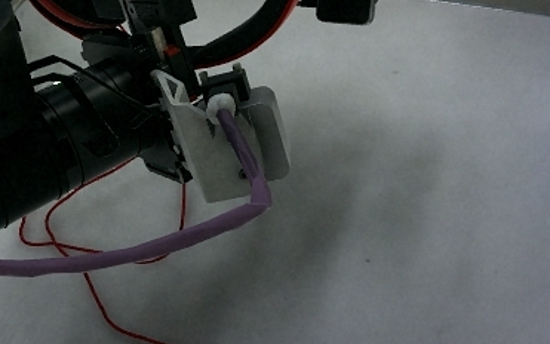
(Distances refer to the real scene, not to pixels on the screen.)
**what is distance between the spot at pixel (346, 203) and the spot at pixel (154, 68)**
roughly 308 mm

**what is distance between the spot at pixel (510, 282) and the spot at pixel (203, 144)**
roughly 339 mm

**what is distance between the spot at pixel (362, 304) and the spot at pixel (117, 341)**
roughly 177 mm

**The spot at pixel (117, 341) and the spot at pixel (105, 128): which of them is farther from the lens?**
the spot at pixel (117, 341)

